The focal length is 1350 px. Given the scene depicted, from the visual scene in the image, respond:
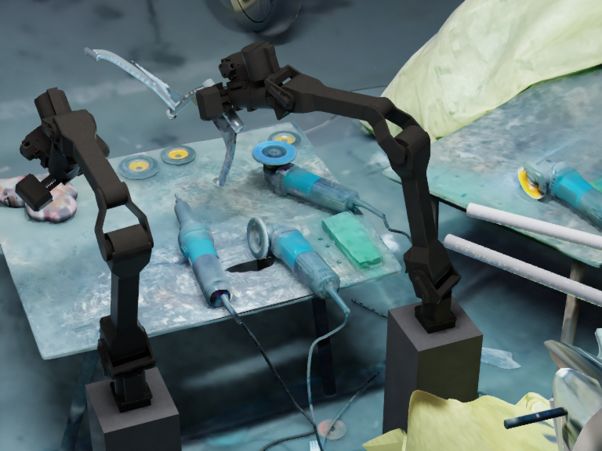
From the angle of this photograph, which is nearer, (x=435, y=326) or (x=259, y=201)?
(x=435, y=326)

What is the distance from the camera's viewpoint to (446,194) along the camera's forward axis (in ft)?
9.713

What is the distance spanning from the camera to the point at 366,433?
115.71 inches

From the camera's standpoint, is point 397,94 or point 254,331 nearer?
point 254,331

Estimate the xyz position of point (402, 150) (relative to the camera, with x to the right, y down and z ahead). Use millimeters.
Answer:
(184, -136, 2459)

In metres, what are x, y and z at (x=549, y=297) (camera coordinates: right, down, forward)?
(0.609, 0.177, 3.312)

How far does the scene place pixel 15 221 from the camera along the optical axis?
2967 millimetres

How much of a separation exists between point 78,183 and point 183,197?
0.249 meters

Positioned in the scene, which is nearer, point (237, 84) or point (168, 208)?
point (237, 84)

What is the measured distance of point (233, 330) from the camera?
3.221m

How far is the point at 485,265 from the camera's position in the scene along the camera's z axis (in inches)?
134.43

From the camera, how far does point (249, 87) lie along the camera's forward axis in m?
2.646

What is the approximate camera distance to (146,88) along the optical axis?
447.1 centimetres

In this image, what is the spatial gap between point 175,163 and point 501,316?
862 millimetres

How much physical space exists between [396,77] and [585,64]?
0.595 m

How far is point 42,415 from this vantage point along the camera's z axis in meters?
3.005

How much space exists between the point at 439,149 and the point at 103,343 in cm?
106.4
